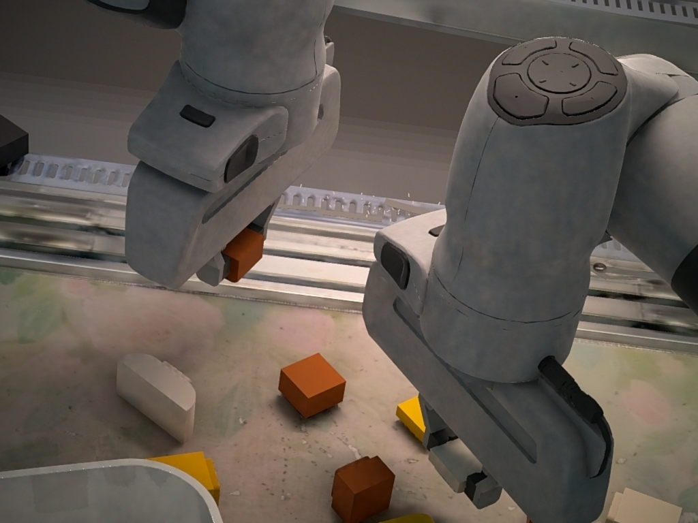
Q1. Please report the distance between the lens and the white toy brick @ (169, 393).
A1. ~1013 mm

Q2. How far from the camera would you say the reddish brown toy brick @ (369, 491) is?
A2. ~977 mm

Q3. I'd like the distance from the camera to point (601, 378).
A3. ~1120 mm

